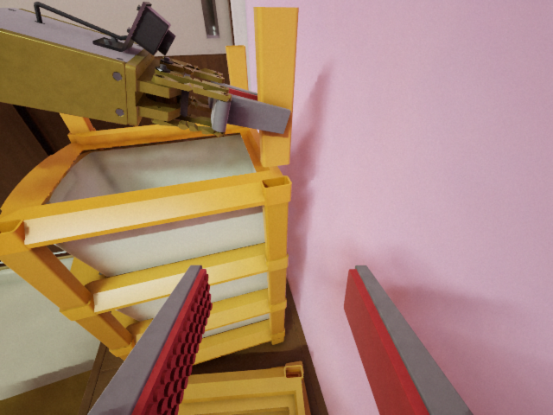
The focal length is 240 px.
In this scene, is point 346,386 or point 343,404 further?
point 343,404

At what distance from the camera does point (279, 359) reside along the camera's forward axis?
58.5cm

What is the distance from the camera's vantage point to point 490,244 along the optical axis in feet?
0.407

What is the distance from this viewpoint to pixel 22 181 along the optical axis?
0.325 m

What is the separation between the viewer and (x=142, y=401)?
0.175 ft

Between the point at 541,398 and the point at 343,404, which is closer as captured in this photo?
the point at 541,398

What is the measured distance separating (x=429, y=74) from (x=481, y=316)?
0.145m

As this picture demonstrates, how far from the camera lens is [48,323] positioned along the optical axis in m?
1.073

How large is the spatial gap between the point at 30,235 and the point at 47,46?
0.675 feet

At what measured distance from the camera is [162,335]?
68mm

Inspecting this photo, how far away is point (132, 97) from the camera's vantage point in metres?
0.160

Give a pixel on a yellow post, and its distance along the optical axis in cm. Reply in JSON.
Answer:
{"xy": [268, 35], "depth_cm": 18.7}

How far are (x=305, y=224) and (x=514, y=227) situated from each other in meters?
0.351

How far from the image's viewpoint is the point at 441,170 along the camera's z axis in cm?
14.6

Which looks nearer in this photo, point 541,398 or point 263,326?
point 541,398

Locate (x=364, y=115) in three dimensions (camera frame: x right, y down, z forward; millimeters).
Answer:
(80, -84, 216)

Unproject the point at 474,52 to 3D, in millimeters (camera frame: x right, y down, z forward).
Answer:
(98, -77, 117)

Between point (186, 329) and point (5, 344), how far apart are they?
1560mm
